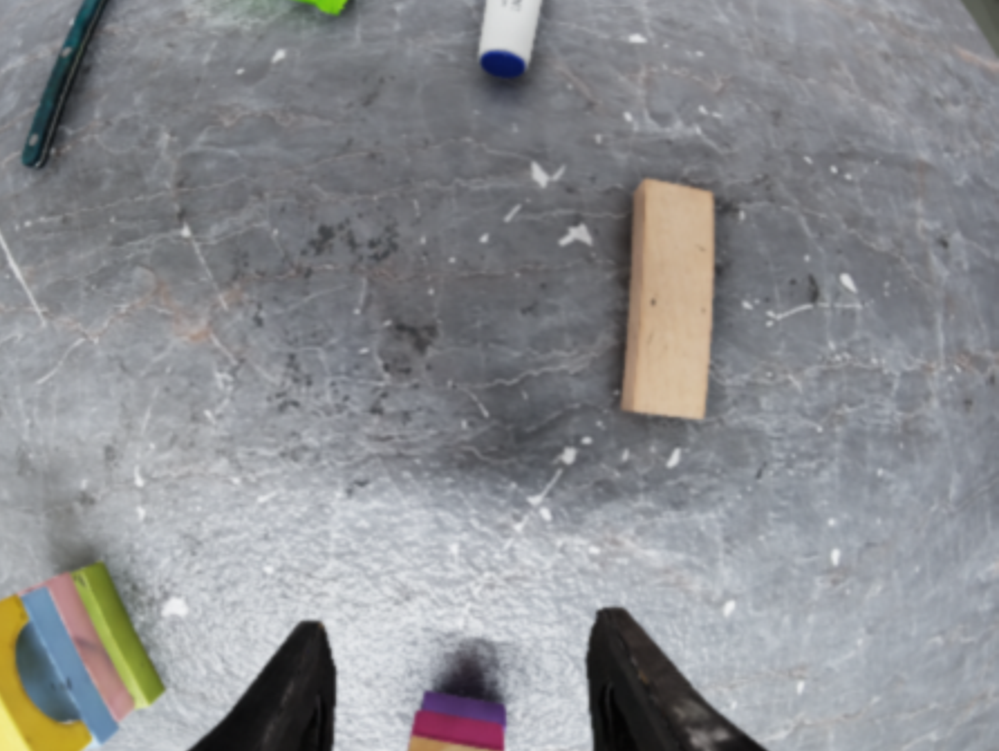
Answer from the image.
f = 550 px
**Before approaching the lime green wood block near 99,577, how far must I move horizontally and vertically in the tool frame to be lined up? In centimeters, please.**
Left: 13.7 cm, down: 5.9 cm.

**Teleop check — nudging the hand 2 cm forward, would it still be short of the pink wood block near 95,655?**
Yes.

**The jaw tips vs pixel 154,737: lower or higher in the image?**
Higher.

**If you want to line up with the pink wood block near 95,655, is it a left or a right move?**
Left.

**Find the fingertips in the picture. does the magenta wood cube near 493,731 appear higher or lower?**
Lower.

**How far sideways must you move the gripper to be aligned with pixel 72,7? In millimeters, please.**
Left: 191 mm.

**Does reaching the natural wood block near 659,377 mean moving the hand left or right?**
Right.

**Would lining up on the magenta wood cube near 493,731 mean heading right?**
Yes.

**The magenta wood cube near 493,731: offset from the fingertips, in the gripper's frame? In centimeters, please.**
Right: 1.5 cm, down: 8.0 cm, forward: 2.1 cm.

